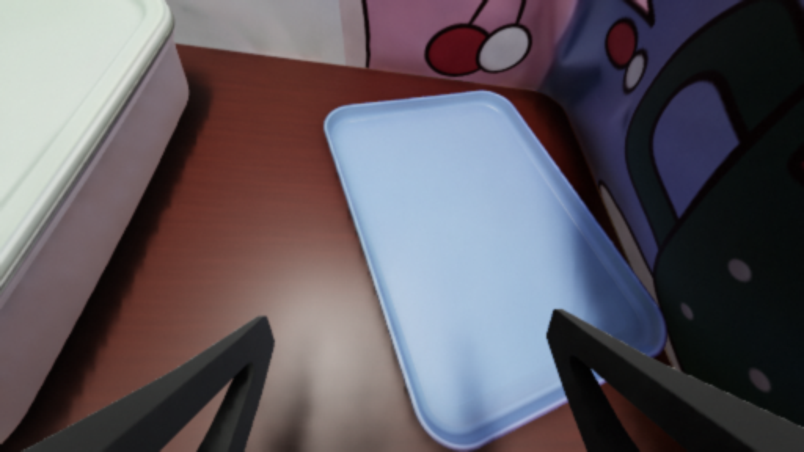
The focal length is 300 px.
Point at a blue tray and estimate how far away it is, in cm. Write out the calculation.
Position in the image: (426, 171)
Endpoints: (400, 99), (560, 406)
Size in the image = √((560 − 400)² + (406 − 99)²) = 346 px
Actual size ≈ 31.4 cm
Distance from the camera = focal length × actual size ÷ size in the image = 300 × 31.4 ÷ 346 = 27.2 cm
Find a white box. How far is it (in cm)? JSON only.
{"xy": [66, 273], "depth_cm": 17.2}
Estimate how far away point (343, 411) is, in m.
0.20
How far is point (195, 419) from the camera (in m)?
0.18
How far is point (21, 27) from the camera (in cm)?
20.4
